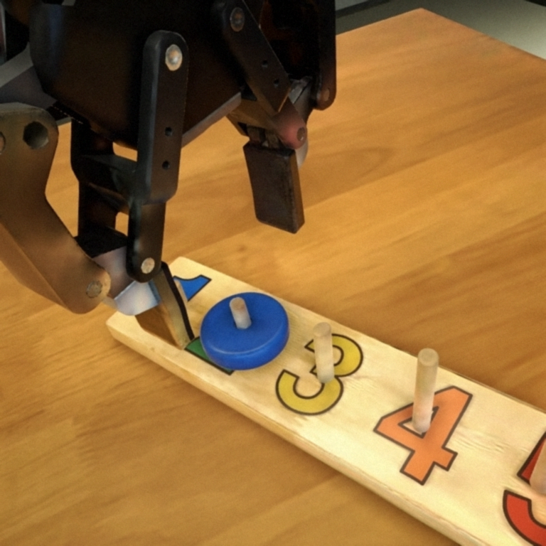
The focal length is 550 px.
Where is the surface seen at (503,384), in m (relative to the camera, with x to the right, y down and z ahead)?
(0.092, 0.044, 0.217)

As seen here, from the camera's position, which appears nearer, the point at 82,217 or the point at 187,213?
the point at 82,217

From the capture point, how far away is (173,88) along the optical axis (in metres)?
0.140

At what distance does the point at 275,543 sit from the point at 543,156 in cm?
26.4

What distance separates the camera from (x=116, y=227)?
1.101 ft

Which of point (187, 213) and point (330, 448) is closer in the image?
point (330, 448)

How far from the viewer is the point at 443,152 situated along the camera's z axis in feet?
1.119

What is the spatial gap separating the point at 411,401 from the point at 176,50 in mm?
145

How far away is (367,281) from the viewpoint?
0.886 feet

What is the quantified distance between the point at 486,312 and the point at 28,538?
0.206m

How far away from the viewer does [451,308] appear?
0.819ft

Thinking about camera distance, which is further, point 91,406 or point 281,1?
point 91,406

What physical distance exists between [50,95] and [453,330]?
18.5 centimetres

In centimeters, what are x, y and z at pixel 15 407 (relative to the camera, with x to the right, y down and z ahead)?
(-11.5, 6.0, 24.6)

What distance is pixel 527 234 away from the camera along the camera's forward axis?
27.7 cm

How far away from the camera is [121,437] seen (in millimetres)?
226

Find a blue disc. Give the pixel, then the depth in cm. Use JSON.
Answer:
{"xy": [217, 335], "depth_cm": 22.9}

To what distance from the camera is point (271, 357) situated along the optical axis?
0.735 feet
